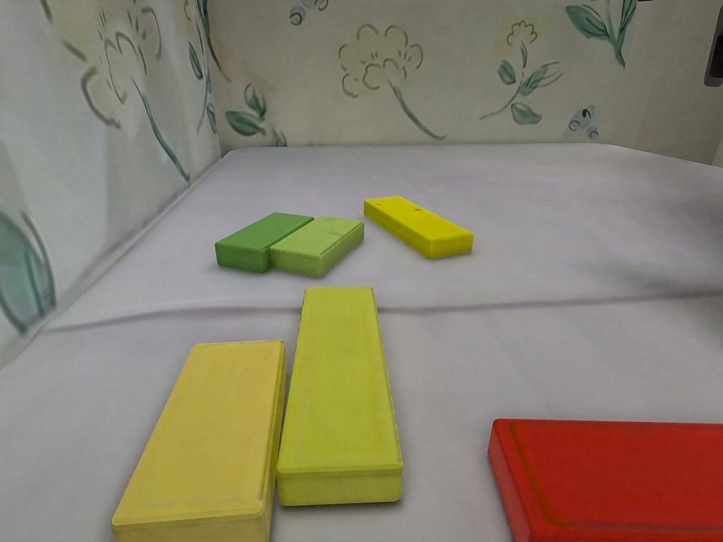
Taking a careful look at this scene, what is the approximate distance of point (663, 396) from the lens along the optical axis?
0.129m

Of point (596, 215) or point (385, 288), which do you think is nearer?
point (385, 288)

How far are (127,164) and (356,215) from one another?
0.488 feet

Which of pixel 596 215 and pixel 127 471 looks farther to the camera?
pixel 596 215

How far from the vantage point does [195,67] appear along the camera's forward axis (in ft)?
1.377

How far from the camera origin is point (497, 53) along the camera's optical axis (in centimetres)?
60.1

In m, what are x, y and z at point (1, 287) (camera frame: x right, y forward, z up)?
(-0.130, 0.146, -0.006)

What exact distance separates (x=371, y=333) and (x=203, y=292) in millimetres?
93

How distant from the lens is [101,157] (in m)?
0.209

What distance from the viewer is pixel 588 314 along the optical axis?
0.175 metres

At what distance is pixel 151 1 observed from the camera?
0.918ft

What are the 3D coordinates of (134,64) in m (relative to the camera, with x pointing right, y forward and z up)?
(-0.147, 0.261, 0.134)

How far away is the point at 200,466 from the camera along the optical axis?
3.52 inches

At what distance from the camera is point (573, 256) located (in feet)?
0.767

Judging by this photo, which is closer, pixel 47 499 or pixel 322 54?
pixel 47 499

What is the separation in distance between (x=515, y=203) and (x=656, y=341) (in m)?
0.196

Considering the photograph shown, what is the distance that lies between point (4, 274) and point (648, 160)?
652 millimetres
